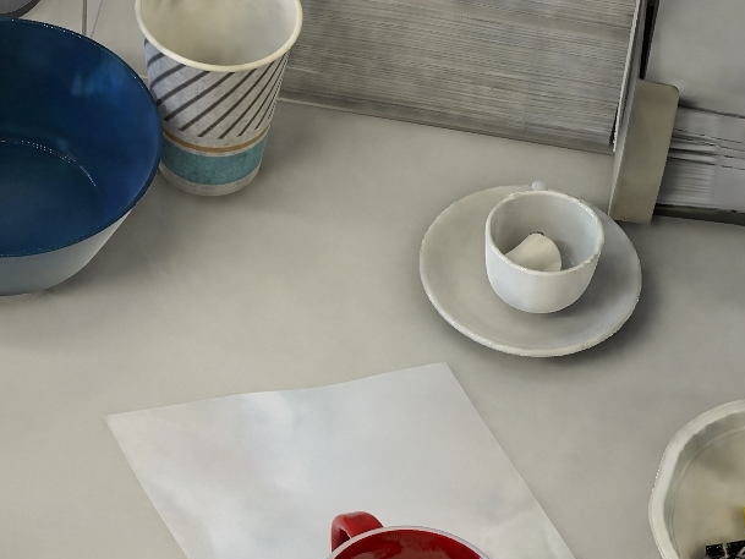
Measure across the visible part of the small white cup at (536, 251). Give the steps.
Actual size ≈ 6.7 cm
Opposite edges: (509, 304), (567, 195)
Size in pixels = sqrt((567 - 509)^2 + (304 - 195)^2) = 123 px
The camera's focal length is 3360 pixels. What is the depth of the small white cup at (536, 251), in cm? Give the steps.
Depth = focal length * actual size / size in pixels = 3360 * 6.7 / 123 = 183.0 cm
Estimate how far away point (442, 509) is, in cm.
173.5
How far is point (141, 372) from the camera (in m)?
1.773
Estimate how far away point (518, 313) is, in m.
1.813
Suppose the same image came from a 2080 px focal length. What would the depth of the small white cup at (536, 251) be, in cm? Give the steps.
Depth = focal length * actual size / size in pixels = 2080 * 6.7 / 123 = 113.3 cm
